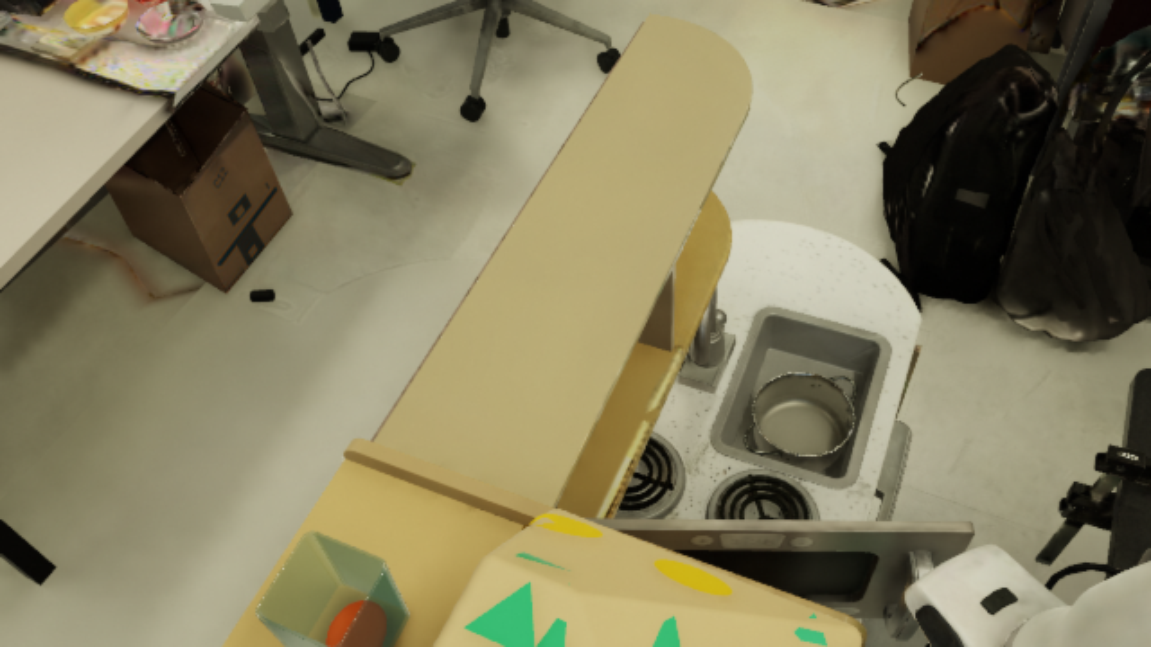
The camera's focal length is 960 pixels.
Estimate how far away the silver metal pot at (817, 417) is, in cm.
120.2
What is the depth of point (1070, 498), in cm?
102.1
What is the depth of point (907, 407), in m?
1.879
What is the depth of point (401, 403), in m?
0.761
